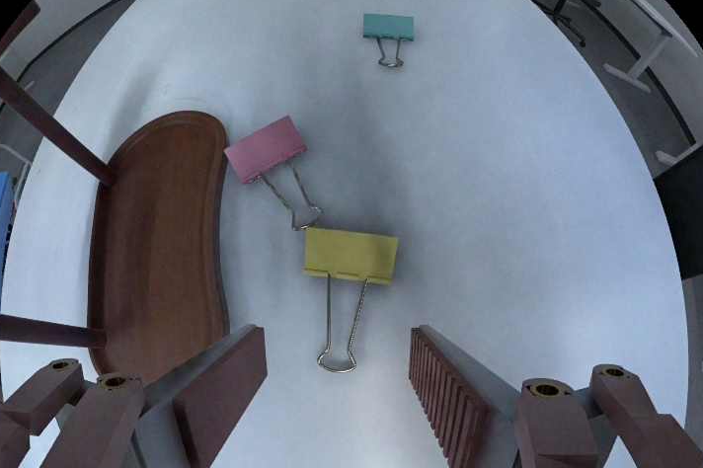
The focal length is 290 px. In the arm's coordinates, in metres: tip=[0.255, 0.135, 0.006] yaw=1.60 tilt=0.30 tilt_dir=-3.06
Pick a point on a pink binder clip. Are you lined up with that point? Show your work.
Pink binder clip: at (279, 137)
Going straight down, the gripper lands at: (343, 346)
Gap right in the image ≈ -0.043 m
Gap up in the image ≈ 0.134 m
Image right, in the arm's axes = (cos(yaw), sin(yaw)) = (cos(1.60), sin(1.60)) = (-0.029, 1.000)
Image up, in the arm's axes = (-sin(yaw), cos(yaw)) = (-1.000, -0.029)
Move = gap right × image right + gap up × image up = -0.043 × (-0.029, 1.000) + 0.134 × (-1.000, -0.029) = (-0.133, -0.047) m
Goal = tip + move = (0.255, 0.135) + (-0.133, -0.047) = (0.122, 0.088) m
Length of the move = √((-0.133)² + (-0.047)²) = 0.141 m
Lined up (within 0.02 m)? 0.141 ≥ 0.02, so no
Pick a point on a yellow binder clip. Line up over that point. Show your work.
Yellow binder clip: at (369, 266)
Going straight down, the gripper lands at: (343, 346)
Gap right in the image ≈ 0.015 m
Gap up in the image ≈ 0.045 m
Image right, in the arm's axes = (cos(yaw), sin(yaw)) = (cos(1.60), sin(1.60)) = (-0.029, 1.000)
Image up, in the arm's axes = (-sin(yaw), cos(yaw)) = (-1.000, -0.029)
Move = gap right × image right + gap up × image up = 0.015 × (-0.029, 1.000) + 0.045 × (-1.000, -0.029) = (-0.045, 0.014) m
Goal = tip + move = (0.255, 0.135) + (-0.045, 0.014) = (0.210, 0.149) m
Length of the move = √((-0.045)² + 0.014²) = 0.047 m
Lined up before the move (within 0.02 m)? 0.047 ≥ 0.02, so no
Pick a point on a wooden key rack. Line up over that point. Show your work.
Wooden key rack: at (178, 213)
Going straight down, the gripper lands at: (343, 346)
Gap right in the image ≈ -0.117 m
Gap up in the image ≈ 0.085 m
Image right, in the arm's axes = (cos(yaw), sin(yaw)) = (cos(1.60), sin(1.60)) = (-0.029, 1.000)
Image up, in the arm's axes = (-sin(yaw), cos(yaw)) = (-1.000, -0.029)
Move = gap right × image right + gap up × image up = -0.117 × (-0.029, 1.000) + 0.085 × (-1.000, -0.029) = (-0.082, -0.119) m
Goal = tip + move = (0.255, 0.135) + (-0.082, -0.119) = (0.173, 0.016) m
Length of the move = √((-0.082)² + (-0.119)²) = 0.145 m
Lined up before the move (within 0.02 m)? 0.145 ≥ 0.02, so no
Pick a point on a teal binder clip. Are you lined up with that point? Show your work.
Teal binder clip: at (384, 28)
Going straight down, the gripper lands at: (343, 346)
Gap right in the image ≈ 0.038 m
Gap up in the image ≈ 0.289 m
Image right, in the arm's axes = (cos(yaw), sin(yaw)) = (cos(1.60), sin(1.60)) = (-0.029, 1.000)
Image up, in the arm's axes = (-sin(yaw), cos(yaw)) = (-1.000, -0.029)
Move = gap right × image right + gap up × image up = 0.038 × (-0.029, 1.000) + 0.289 × (-1.000, -0.029) = (-0.290, 0.030) m
Goal = tip + move = (0.255, 0.135) + (-0.290, 0.030) = (-0.035, 0.165) m
Length of the move = √((-0.290)² + 0.030²) = 0.292 m
Lined up (within 0.02 m)? 0.292 ≥ 0.02, so no
